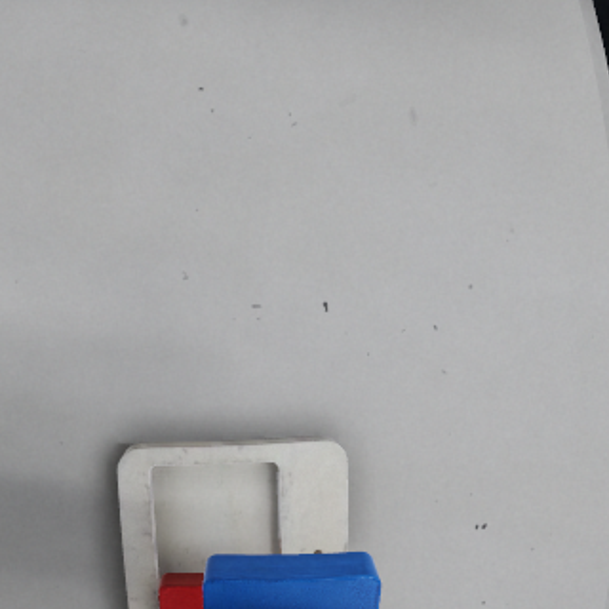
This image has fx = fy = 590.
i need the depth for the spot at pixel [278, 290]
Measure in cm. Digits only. 16.3
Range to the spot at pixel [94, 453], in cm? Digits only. 15.4
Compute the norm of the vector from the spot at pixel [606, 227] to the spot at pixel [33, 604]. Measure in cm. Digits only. 21.7
